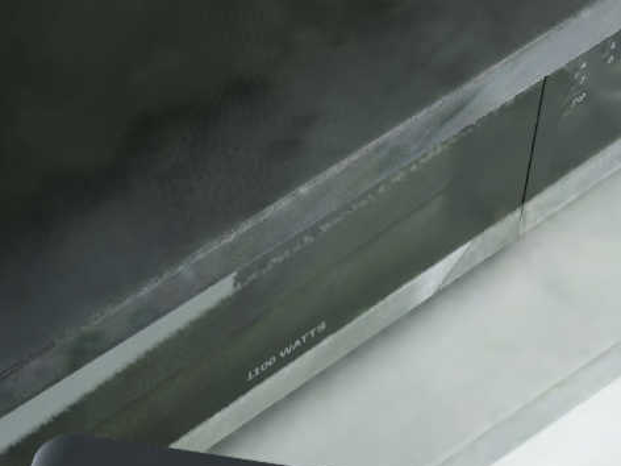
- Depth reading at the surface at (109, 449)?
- approximately 3.6ft
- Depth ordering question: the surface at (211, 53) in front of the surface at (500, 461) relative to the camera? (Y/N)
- Y
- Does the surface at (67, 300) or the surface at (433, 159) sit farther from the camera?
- the surface at (433, 159)
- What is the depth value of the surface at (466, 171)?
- approximately 7.1ft
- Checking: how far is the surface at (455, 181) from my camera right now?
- approximately 7.1ft
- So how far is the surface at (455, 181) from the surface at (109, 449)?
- approximately 3.6ft
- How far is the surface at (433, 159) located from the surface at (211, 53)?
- approximately 1.3ft
